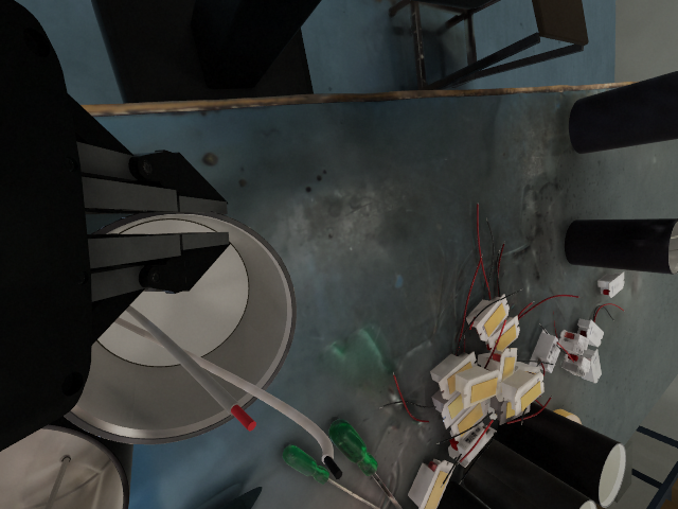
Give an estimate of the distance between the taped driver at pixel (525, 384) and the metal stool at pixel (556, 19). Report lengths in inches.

50.6 inches

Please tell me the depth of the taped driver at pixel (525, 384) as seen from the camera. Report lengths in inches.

20.3 inches

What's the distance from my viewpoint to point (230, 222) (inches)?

5.8 inches

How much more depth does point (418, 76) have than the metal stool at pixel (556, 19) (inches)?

12.1 inches

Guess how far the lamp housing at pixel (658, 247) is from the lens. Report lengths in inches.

22.8 inches

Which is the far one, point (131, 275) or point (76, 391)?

Point (131, 275)

